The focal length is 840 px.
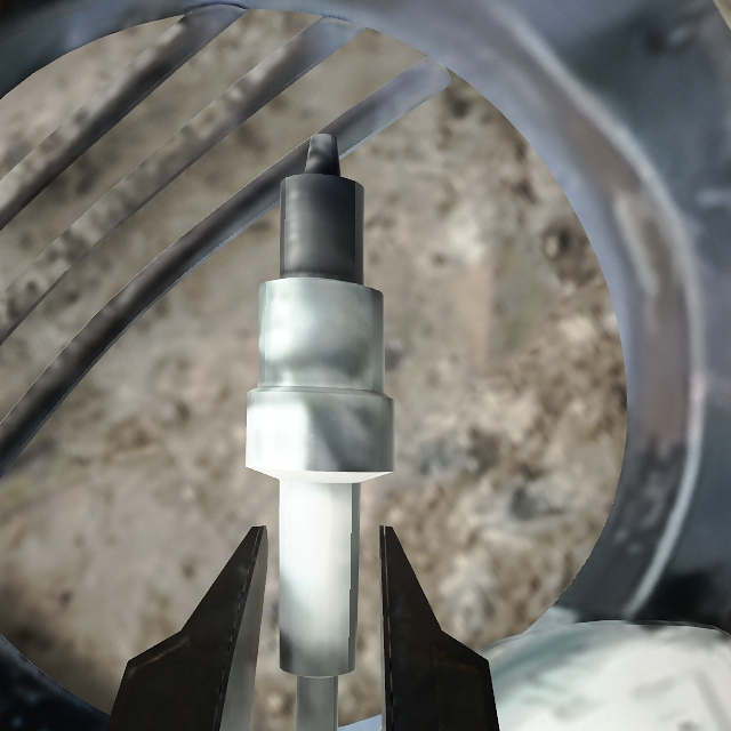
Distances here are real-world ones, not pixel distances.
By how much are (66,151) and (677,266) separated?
0.145m

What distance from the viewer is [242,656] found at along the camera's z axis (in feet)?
0.342

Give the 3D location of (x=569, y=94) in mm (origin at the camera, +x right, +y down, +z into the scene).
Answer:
(45, -60, 187)

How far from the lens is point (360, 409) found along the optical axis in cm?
11.4

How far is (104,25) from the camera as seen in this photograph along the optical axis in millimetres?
202

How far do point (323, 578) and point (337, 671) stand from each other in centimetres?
1.3

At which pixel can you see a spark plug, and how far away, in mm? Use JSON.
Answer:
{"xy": [316, 298], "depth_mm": 116}

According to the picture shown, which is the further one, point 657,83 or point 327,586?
point 657,83

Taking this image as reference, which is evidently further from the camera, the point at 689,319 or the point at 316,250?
the point at 689,319

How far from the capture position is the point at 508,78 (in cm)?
19.1

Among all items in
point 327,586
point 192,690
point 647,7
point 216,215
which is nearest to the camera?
point 192,690

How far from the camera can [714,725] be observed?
18.0 centimetres

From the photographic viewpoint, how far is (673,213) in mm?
185

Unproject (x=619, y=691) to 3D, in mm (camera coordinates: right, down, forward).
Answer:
(55, 70, 181)

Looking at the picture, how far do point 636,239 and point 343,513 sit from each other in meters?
0.108

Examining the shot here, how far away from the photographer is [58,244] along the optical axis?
202 millimetres

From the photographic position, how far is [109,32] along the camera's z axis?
0.204 meters
